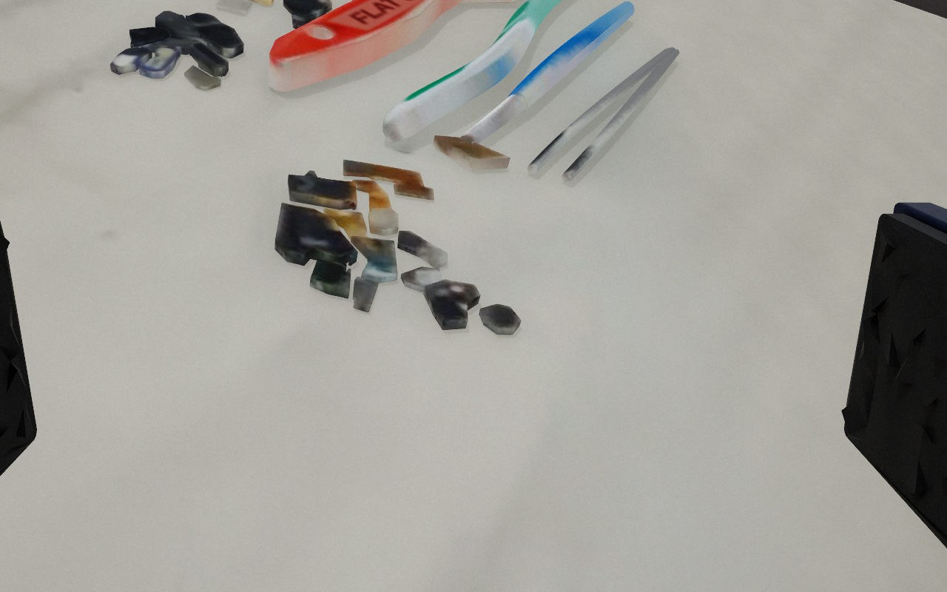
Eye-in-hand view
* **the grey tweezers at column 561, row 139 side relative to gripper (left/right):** right
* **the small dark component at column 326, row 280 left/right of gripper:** left
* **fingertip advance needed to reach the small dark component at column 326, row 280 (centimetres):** 12.7
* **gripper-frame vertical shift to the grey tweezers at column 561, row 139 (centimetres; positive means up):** -1.3
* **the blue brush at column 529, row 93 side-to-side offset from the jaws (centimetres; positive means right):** 2.8
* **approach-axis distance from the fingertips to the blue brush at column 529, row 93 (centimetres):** 22.4
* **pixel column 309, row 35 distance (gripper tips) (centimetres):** 22.5
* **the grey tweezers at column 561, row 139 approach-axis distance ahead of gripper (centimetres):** 20.7
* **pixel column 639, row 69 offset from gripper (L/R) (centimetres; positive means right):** 7.6
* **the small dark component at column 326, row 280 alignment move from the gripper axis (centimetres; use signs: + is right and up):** -3.2, -3.6
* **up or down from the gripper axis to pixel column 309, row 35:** up
